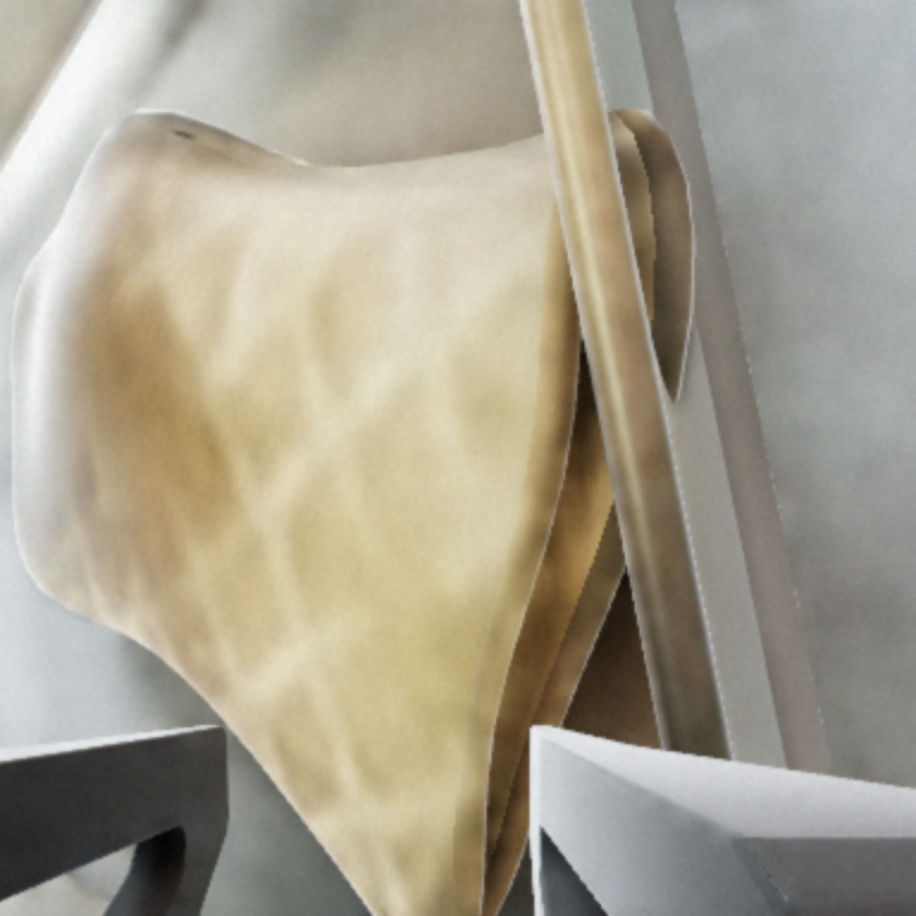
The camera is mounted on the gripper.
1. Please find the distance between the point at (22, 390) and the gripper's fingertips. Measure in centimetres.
24.6
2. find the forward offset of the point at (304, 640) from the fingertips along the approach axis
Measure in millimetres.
62
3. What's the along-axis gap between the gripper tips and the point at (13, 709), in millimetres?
336
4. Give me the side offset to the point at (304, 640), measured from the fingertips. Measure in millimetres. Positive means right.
-24
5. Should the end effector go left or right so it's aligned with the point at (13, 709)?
left
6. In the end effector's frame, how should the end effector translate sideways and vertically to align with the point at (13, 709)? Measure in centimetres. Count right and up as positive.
(-25.9, -13.6)
